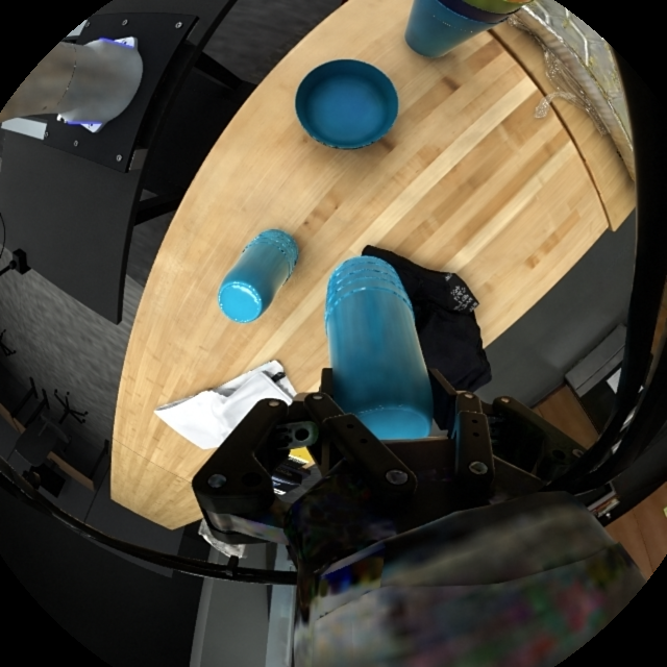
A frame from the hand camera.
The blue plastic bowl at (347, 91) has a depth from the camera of 10 inches.
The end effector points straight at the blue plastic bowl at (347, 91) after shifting 0 inches left and 12 inches up.
